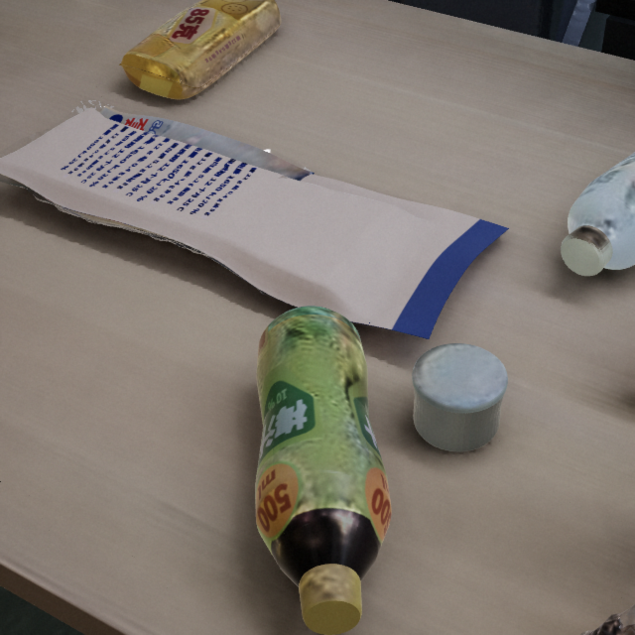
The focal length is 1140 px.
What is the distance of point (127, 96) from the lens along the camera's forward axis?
984mm

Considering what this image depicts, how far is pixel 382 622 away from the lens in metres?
0.57

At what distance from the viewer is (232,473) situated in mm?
653

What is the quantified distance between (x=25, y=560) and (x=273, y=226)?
11.37 inches

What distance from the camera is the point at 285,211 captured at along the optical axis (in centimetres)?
79.9

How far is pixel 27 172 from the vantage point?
83.5cm

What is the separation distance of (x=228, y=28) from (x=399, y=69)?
0.16m

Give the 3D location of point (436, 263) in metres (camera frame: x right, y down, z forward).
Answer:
(0.080, -0.036, 0.767)

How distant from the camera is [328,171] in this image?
0.89 m

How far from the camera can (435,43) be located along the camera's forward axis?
1.05m

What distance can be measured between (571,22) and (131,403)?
0.80 metres

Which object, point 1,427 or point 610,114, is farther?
point 610,114

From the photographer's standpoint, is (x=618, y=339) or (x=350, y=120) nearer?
(x=618, y=339)

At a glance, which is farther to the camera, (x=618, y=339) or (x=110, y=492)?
(x=618, y=339)

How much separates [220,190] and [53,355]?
0.579 feet

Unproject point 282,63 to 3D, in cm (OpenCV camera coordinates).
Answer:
(-3.2, -22.8, 102.3)

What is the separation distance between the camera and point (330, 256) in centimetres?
75.8
